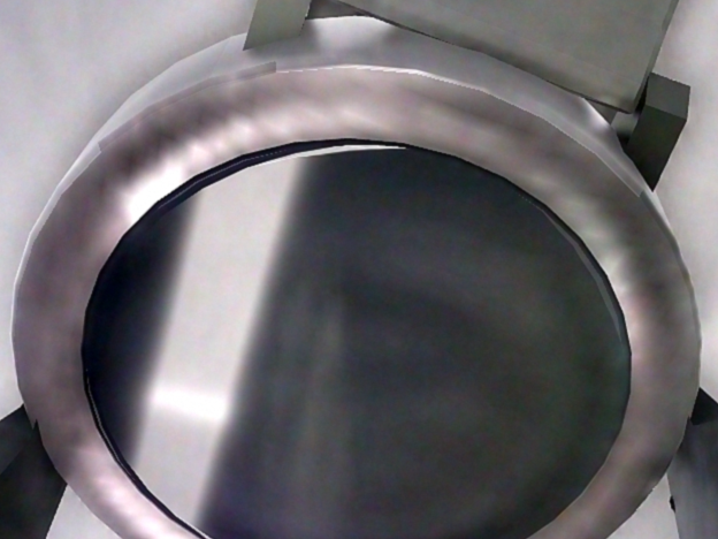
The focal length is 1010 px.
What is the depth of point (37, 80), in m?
0.072
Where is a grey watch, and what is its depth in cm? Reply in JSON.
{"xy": [448, 327], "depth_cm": 6.6}
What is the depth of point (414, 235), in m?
0.062
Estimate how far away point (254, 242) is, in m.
0.063
